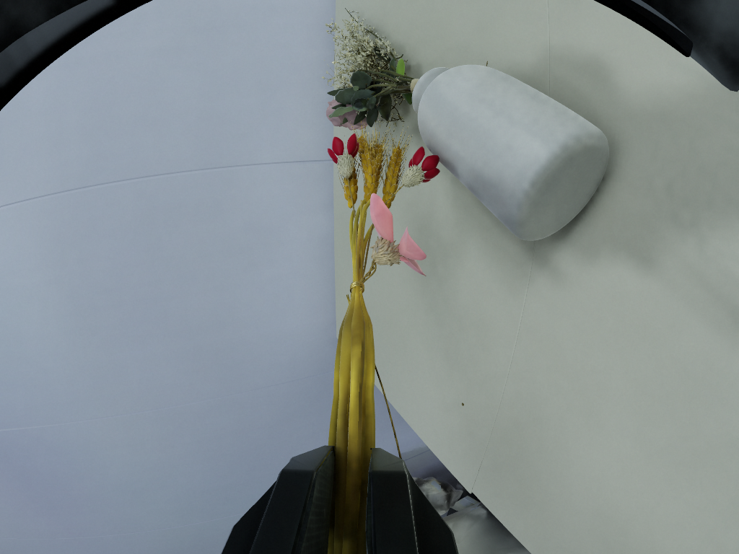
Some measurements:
What planar nudge makes the fingers point straight at the white vase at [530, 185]?
A. left by 8.0 centimetres, up by 8.4 centimetres
B. right by 8.0 centimetres, down by 8.4 centimetres
C. left by 8.0 centimetres, down by 8.4 centimetres
D. right by 8.0 centimetres, up by 8.4 centimetres
Answer: D.
For the tool to point directly at the flower bouquet at [361, 109], does it move up or down in the camera picture?
A. down
B. up
Answer: B.
What depth would a depth sensor at the camera report for the flower bouquet at [361, 109]?
A. 8.7 centimetres
B. 16.1 centimetres
C. 56.0 centimetres
D. 30.1 centimetres
Answer: D.
